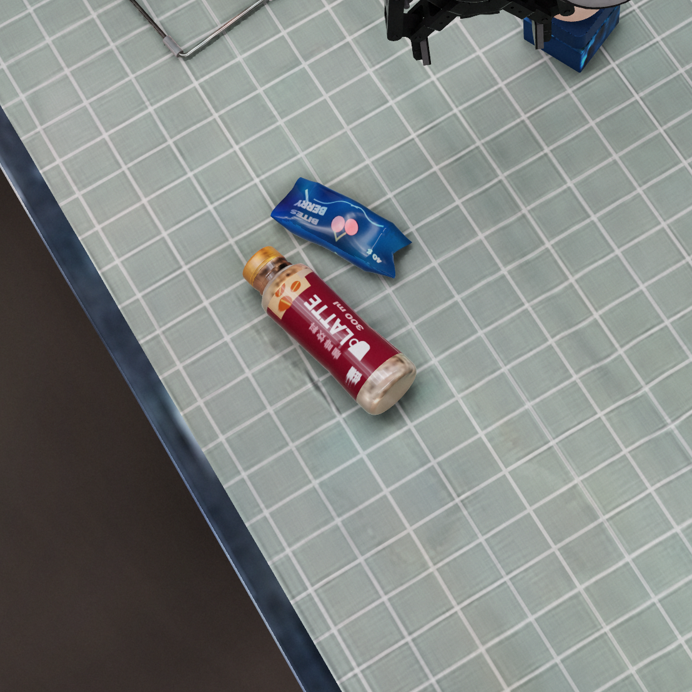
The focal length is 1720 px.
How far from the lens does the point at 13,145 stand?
1598 millimetres

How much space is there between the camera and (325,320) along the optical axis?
1.453 meters

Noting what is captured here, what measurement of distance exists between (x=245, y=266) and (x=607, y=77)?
1.219 ft

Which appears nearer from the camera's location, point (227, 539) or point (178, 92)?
point (227, 539)

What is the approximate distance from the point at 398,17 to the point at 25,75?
0.446 m

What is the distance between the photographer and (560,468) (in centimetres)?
144.8

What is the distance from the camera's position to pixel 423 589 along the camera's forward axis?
1.430m

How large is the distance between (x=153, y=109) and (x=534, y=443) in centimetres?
47.2

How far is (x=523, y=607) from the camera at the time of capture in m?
1.417

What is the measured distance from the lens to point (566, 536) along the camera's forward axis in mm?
1431

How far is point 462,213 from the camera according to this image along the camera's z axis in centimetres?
152.7

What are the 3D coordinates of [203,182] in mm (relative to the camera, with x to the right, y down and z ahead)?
(-130, -149, 1564)

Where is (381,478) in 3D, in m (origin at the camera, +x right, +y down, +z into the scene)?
(0.031, 0.113, 1.463)

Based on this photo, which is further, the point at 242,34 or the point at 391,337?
the point at 242,34

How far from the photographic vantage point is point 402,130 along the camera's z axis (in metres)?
1.558

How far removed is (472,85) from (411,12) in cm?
21.4

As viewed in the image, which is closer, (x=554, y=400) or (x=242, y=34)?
(x=554, y=400)
